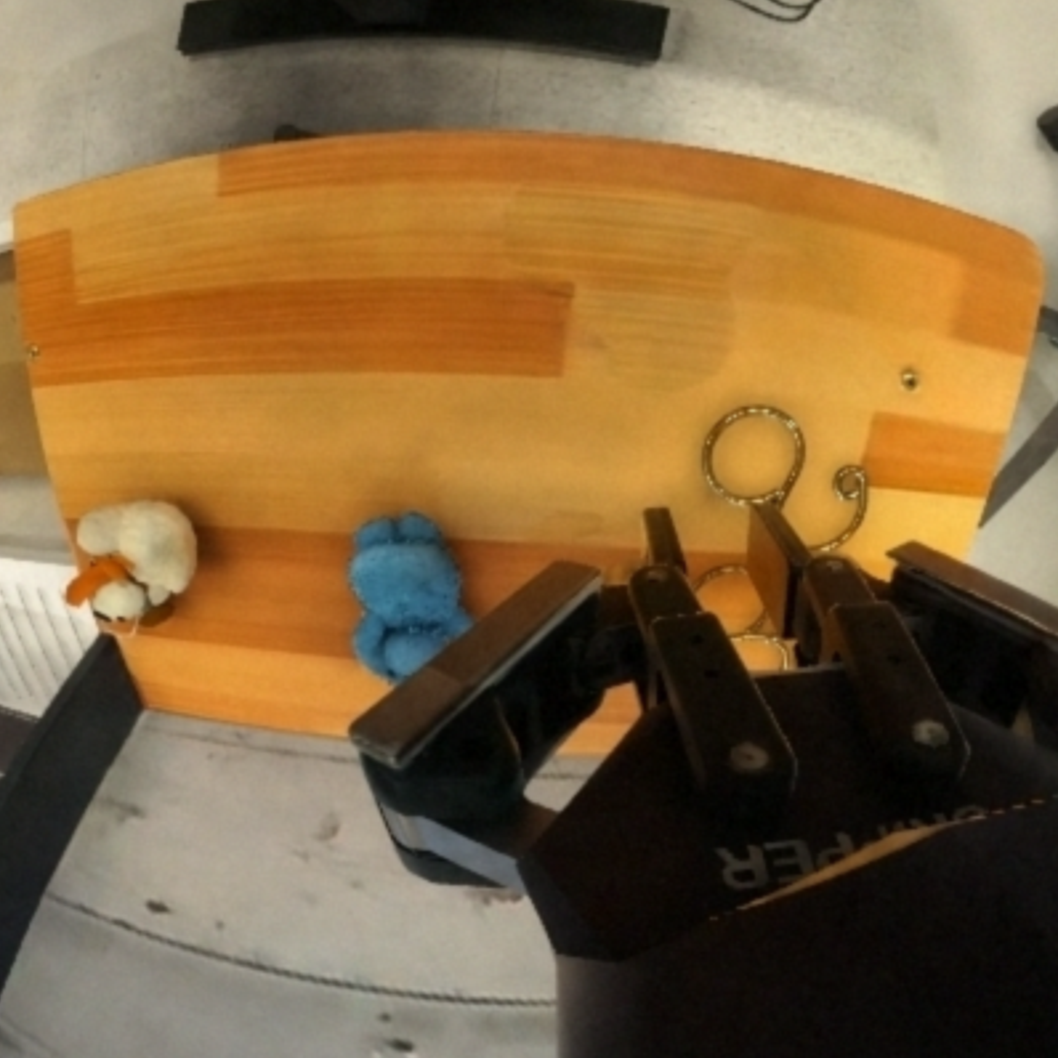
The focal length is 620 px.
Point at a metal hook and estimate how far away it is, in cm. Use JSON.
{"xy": [753, 410], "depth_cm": 19.6}
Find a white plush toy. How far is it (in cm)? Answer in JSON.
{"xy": [134, 551], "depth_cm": 17.6}
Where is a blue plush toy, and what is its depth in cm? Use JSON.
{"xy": [389, 572], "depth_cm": 19.4}
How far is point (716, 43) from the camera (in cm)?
56.4
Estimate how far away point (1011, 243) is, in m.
0.171
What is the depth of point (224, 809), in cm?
21.7
